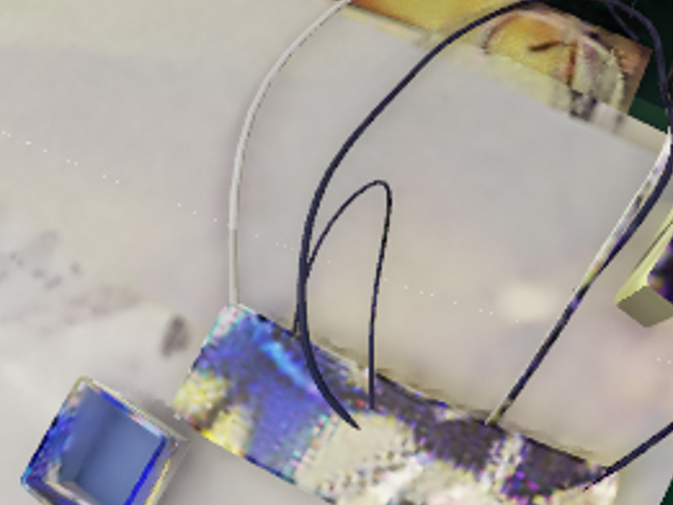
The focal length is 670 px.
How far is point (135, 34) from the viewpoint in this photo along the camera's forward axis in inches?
17.63

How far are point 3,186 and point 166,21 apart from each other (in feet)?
0.54

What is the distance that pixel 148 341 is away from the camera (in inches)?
15.07

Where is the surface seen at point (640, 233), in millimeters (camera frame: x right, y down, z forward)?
(179, -7, 368)

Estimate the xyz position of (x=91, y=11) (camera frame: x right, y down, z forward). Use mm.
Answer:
(-190, -171, 459)

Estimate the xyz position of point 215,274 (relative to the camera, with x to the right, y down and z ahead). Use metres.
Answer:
(-0.071, 0.014, 0.390)

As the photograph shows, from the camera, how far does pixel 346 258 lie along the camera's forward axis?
0.39 meters

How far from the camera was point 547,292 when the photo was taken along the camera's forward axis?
1.199ft

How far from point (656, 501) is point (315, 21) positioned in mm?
365

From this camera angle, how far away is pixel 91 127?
0.43 meters

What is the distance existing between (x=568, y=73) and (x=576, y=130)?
0.04 meters

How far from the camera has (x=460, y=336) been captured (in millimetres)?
365

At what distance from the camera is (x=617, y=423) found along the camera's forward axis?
1.114 feet

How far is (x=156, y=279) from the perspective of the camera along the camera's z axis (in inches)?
15.48

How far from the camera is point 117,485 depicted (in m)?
0.36

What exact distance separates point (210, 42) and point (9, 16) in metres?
0.18
